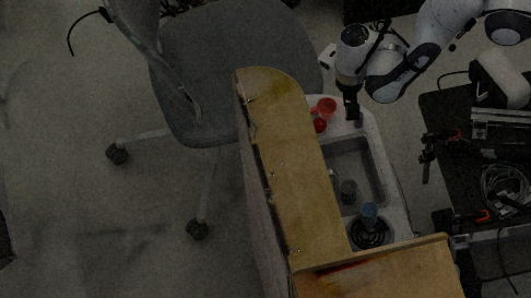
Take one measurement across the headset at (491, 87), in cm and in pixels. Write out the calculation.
Real size ≈ 14.0 cm
Edge pixels: (476, 100), (516, 67)
Size in pixels = √((516 - 476)² + (100 - 67)²) = 52 px
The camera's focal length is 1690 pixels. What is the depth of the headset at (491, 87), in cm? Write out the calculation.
Distance = focal length · real size / size in pixels = 1690 · 14.0 / 52 = 455.0 cm
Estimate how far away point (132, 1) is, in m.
4.76
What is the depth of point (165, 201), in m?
5.30
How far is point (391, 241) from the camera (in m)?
4.57
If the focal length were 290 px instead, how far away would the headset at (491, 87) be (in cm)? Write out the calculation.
Distance = focal length · real size / size in pixels = 290 · 14.0 / 52 = 78.1 cm
